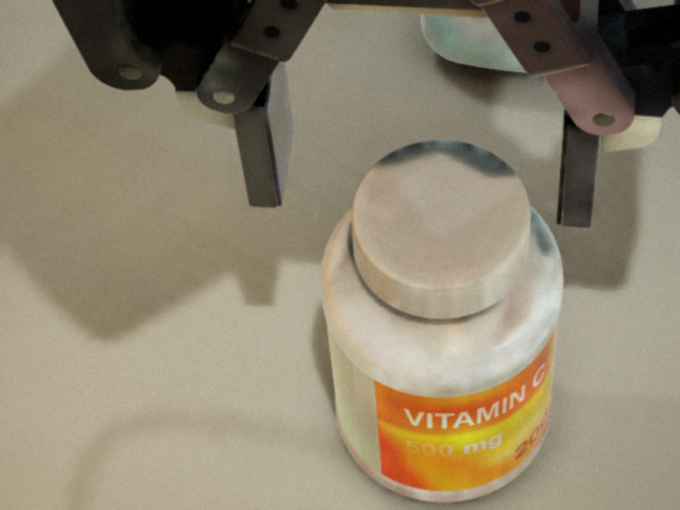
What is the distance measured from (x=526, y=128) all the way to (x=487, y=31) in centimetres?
3.1

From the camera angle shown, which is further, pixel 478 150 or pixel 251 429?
pixel 251 429

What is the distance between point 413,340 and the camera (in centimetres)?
40.2

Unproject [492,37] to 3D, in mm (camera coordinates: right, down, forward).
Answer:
(43, -62, 514)

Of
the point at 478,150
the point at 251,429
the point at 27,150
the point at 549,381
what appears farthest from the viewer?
the point at 27,150

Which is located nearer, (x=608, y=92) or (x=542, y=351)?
(x=608, y=92)

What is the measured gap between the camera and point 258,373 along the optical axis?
48.4 centimetres

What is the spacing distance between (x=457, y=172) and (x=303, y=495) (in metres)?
0.108

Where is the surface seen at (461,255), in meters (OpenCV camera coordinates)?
(0.026, 0.000, 0.389)

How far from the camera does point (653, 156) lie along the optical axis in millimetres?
514

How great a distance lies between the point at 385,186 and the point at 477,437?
69mm

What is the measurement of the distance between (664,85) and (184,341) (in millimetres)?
187

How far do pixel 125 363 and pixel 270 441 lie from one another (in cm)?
4.6

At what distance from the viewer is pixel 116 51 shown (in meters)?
0.346

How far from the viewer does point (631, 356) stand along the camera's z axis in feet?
1.576

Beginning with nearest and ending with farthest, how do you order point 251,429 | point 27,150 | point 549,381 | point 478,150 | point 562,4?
1. point 562,4
2. point 478,150
3. point 549,381
4. point 251,429
5. point 27,150

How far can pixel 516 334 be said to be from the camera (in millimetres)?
403

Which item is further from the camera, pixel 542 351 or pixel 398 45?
pixel 398 45

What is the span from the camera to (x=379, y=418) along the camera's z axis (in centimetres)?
42.8

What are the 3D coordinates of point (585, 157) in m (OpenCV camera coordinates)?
(0.049, -0.019, 0.363)

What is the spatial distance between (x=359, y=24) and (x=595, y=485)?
0.164 meters

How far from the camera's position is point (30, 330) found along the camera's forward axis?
0.495 meters

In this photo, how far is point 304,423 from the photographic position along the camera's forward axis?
0.475 metres
